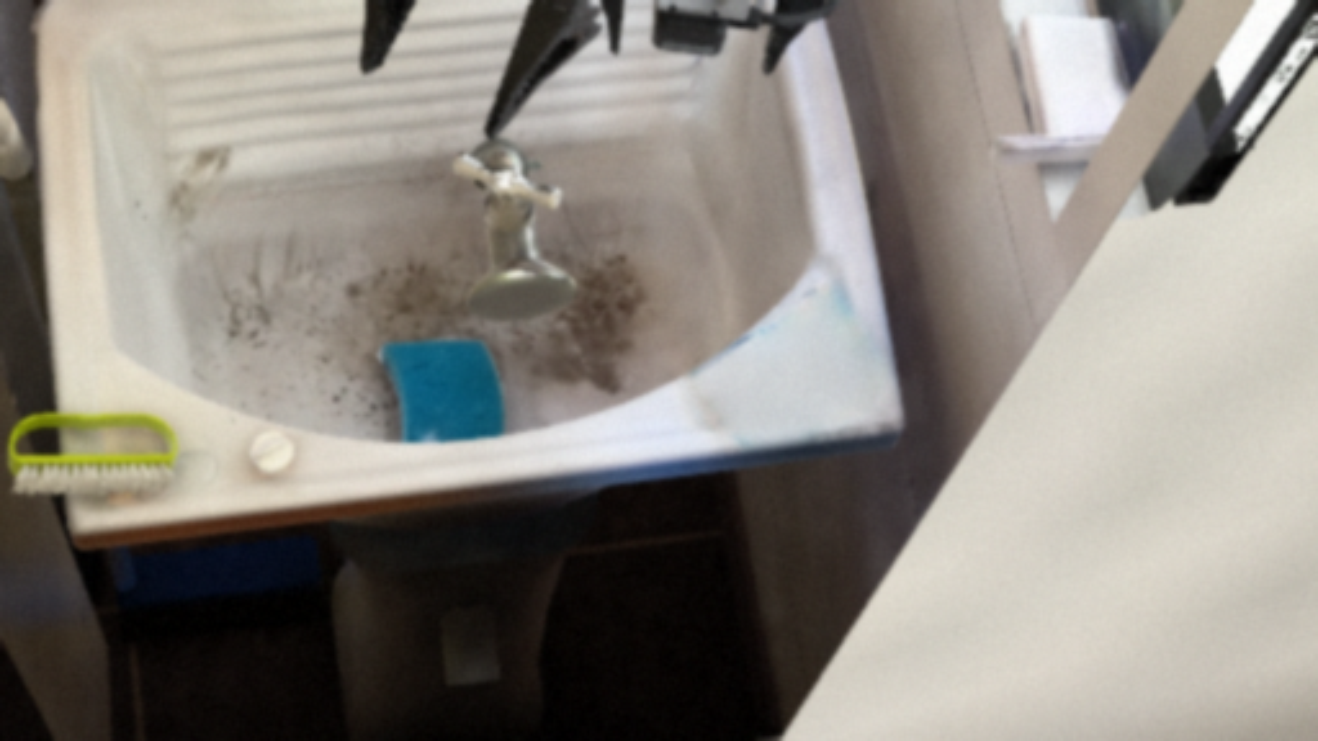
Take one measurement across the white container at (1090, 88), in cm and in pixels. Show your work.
Real size ≈ 8.6 cm
Edges: (1060, 18), (1060, 162)
Size in the image = 162 - 18 = 144 px
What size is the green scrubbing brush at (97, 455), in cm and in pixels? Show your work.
Real size ≈ 9.8 cm
Edges: (8, 455), (177, 455)
Size in the image = 177 - 8 = 169 px
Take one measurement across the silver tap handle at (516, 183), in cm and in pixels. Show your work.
Real size ≈ 5.6 cm
Edges: (453, 165), (560, 197)
Size in the image = √((560 - 453)² + (197 - 165)²) = 112 px
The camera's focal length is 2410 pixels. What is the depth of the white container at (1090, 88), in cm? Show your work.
Distance = focal length × real size / size in the image = 2410 × 8.6 / 144 = 143.9 cm
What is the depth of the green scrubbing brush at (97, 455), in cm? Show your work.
Distance = focal length × real size / size in the image = 2410 × 9.8 / 169 = 139.8 cm
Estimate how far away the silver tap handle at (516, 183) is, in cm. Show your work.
Distance = focal length × real size / size in the image = 2410 × 5.6 / 112 = 120.5 cm
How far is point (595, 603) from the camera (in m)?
2.404
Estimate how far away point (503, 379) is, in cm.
178.7
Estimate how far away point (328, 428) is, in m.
1.752
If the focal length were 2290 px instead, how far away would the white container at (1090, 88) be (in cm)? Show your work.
Distance = focal length × real size / size in the image = 2290 × 8.6 / 144 = 136.8 cm
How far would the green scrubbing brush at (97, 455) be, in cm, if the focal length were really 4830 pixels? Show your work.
Distance = focal length × real size / size in the image = 4830 × 9.8 / 169 = 280.1 cm
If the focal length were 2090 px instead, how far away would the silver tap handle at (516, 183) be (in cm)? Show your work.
Distance = focal length × real size / size in the image = 2090 × 5.6 / 112 = 104.5 cm
